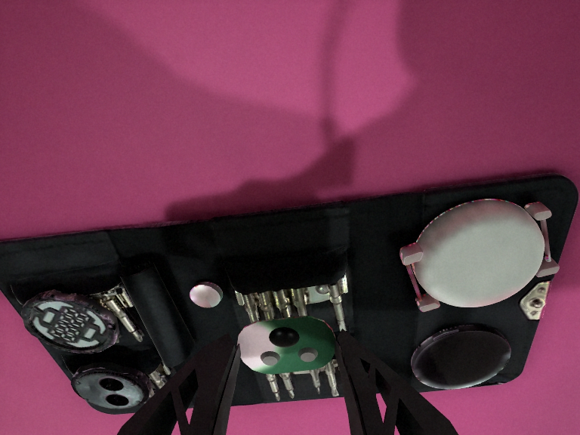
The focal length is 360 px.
Comparing how far point [337, 303] and the black round watch glass at [439, 353] are from the camera, the farther is the black round watch glass at [439, 353].
The green white circuit board at [300, 343] and point [85, 276] sit about 80mm from each other.
The extra depth of the round watch display disc at [57, 326] over the green white circuit board at [300, 343] is 21mm.
The white watch case at [492, 266] is at a depth of 119mm.
The depth of point [85, 276] is 130mm.
